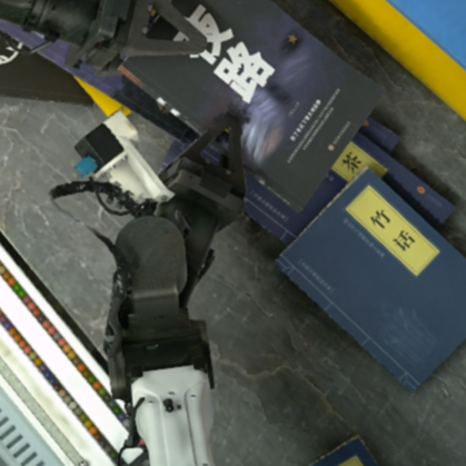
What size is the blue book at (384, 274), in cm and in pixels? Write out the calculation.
Real size ≈ 18.4 cm
Edge pixels: (319, 213), (459, 344)
Apparent size = √((459 - 319)² + (344 - 213)²) = 192 px
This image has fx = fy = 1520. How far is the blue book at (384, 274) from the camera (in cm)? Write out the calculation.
Distance = focal length · real size / apparent size = 1520 · 18.4 / 192 = 145.7 cm
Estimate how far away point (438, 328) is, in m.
1.46
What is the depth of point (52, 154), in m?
1.51
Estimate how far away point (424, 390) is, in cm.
147.8
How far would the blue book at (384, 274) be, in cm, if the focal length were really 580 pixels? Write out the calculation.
Distance = focal length · real size / apparent size = 580 · 18.4 / 192 = 55.6 cm
